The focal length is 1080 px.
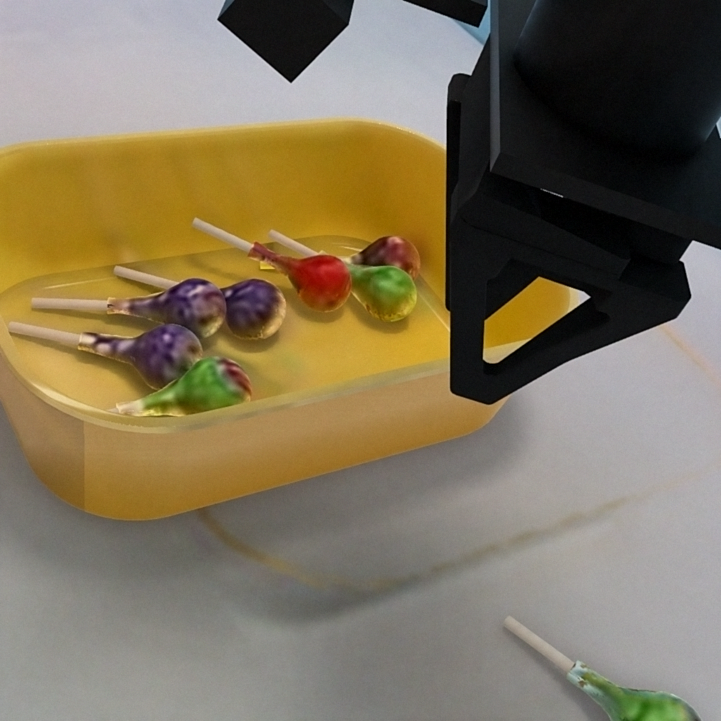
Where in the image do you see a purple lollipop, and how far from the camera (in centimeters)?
(248, 308), 46.9 centimeters

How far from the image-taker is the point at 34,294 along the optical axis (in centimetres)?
47.2

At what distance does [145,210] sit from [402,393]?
159mm

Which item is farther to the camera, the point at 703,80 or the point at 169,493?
the point at 169,493

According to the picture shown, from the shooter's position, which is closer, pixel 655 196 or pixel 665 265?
pixel 655 196

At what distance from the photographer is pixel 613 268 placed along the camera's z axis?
281 mm

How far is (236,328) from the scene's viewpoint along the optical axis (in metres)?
0.472

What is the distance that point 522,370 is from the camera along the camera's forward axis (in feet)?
1.073

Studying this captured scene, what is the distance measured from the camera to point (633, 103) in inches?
10.39

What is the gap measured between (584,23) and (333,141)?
10.56 inches

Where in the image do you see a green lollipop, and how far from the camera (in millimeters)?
(656,710), 367 millimeters

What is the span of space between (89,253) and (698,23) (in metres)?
0.307

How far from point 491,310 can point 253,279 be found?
14.5 centimetres

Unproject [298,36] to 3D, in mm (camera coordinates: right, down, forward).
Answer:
(-15, -80, 267)

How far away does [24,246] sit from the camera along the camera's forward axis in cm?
46.1

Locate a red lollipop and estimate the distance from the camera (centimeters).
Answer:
(325, 272), 49.5 centimeters

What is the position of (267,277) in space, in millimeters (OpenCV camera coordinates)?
(-45, -40, 520)

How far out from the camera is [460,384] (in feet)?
1.105

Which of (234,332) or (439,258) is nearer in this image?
(234,332)

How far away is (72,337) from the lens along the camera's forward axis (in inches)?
17.60
